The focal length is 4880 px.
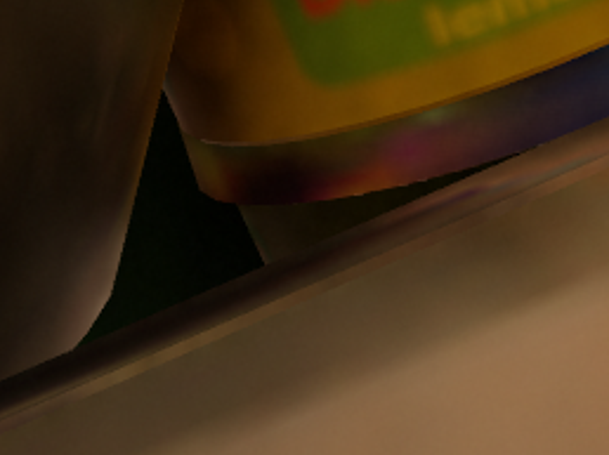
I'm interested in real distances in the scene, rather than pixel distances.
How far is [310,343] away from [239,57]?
0.144 ft

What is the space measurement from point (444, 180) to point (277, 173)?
0.024 meters

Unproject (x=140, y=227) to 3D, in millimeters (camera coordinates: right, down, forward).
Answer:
(-24, 0, 708)

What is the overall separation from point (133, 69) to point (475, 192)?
4.8cm

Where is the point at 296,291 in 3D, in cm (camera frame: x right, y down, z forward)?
(-0.1, 0.8, 60.7)

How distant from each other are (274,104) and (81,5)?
0.166 ft

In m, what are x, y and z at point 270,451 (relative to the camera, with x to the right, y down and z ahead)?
(-0.004, 0.028, 0.608)

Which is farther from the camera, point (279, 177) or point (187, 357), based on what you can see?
point (279, 177)

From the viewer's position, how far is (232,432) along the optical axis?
0.606 m

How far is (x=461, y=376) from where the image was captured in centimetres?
61.6

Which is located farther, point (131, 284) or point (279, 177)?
point (131, 284)

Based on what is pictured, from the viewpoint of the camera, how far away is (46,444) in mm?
597

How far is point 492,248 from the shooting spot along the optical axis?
2.014ft

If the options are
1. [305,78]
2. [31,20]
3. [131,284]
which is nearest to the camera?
[31,20]

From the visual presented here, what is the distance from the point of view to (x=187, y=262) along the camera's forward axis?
712 mm

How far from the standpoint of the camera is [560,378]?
621 mm

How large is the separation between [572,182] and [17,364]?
0.074 meters

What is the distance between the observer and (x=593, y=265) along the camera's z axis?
2.032 ft

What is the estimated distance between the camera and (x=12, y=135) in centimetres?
58.7

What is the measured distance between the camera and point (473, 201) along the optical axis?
618 millimetres

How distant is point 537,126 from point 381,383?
4.4 cm

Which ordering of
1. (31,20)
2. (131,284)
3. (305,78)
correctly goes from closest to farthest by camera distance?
(31,20) → (305,78) → (131,284)
